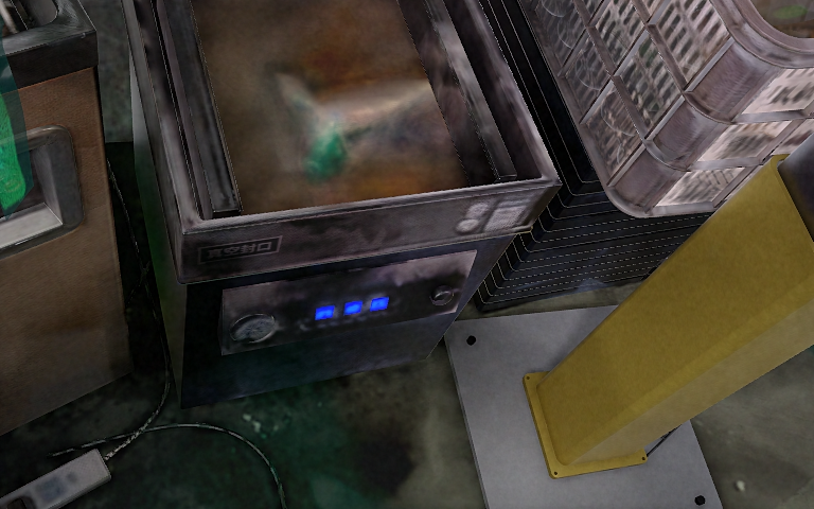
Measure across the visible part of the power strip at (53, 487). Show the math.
True span: about 5.4 cm
Edge pixels: (46, 474), (63, 505)
Span in the image = sqrt((63 - 46)^2 + (505 - 474)^2) = 35 px
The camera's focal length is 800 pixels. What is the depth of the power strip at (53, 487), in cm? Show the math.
Depth = focal length * true span / span in the image = 800 * 5.4 / 35 = 123.4 cm
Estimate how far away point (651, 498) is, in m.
1.44
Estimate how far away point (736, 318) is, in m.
0.96
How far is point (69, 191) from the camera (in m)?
0.79
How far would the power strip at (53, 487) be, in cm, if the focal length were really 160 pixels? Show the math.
Depth = focal length * true span / span in the image = 160 * 5.4 / 35 = 24.7 cm
